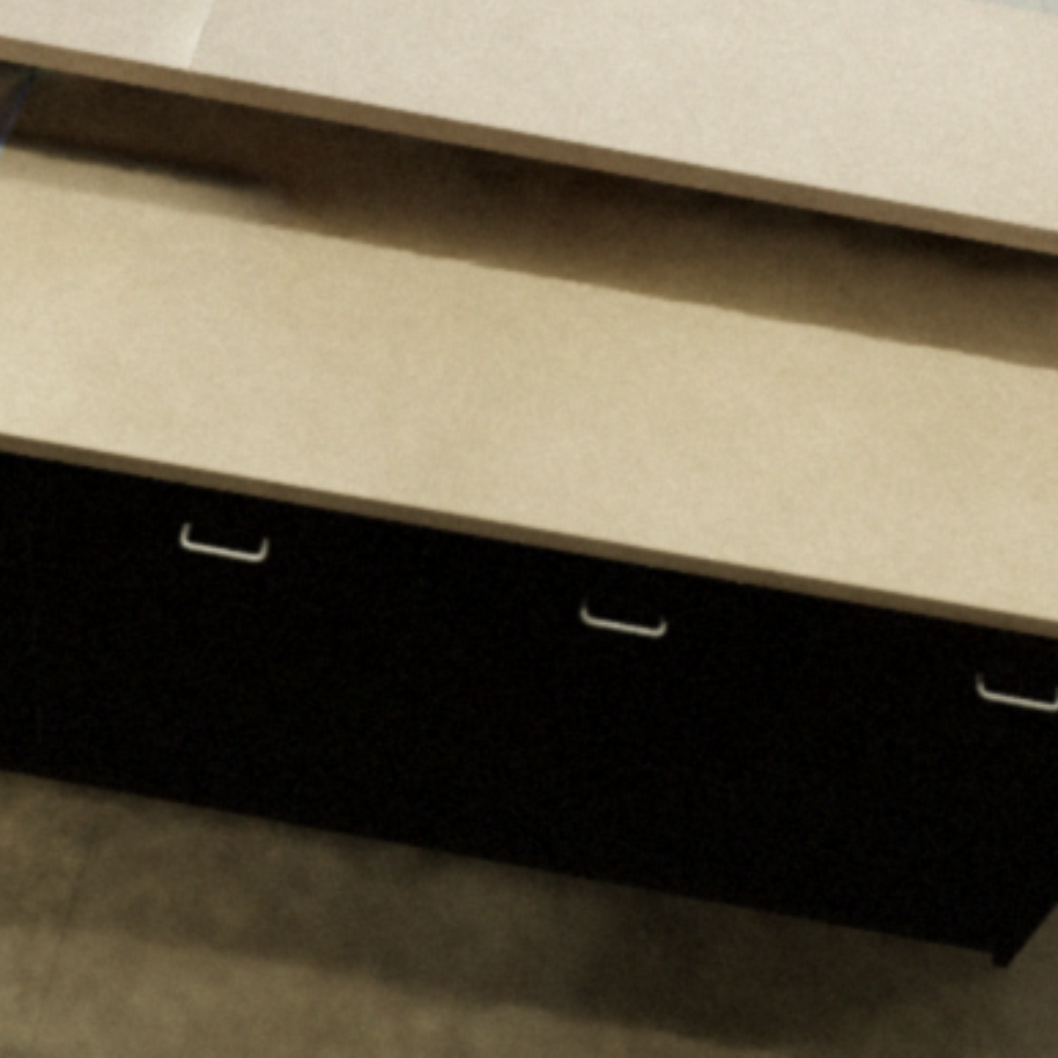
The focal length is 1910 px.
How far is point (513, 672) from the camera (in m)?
2.439
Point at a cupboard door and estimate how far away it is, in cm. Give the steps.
Position in the image: (557, 692)
Edges: (401, 674), (764, 741)
Size in pixels = √((764 − 401)² + (741 − 674)²) = 369 px
Physical size ≈ 47.8 cm
Depth = focal length × physical size ÷ size in pixels = 1910 × 47.8 ÷ 369 = 247.4 cm
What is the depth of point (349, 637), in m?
2.427
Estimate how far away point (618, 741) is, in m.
2.527
